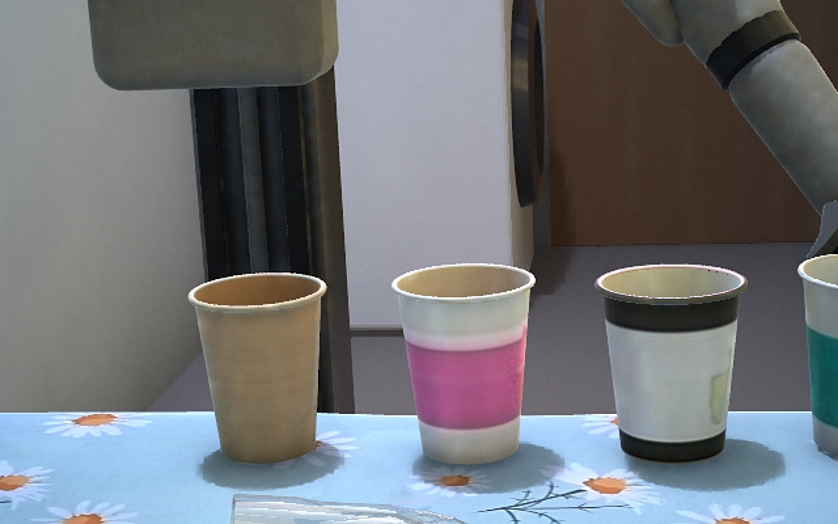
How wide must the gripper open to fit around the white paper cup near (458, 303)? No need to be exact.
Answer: Approx. 6 cm
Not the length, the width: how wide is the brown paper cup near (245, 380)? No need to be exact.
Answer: Approx. 6 cm
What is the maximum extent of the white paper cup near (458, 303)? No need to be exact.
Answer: Approx. 11 cm
